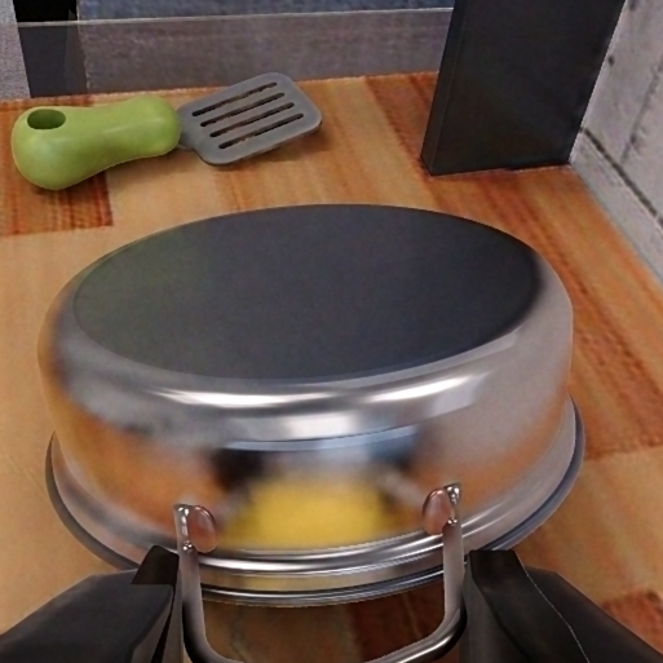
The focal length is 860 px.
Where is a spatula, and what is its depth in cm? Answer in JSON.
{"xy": [43, 140], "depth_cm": 22.8}
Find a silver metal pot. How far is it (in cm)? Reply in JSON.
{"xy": [317, 344], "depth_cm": 12.5}
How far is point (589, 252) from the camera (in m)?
0.24
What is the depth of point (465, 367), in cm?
11.9
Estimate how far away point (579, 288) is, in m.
0.23
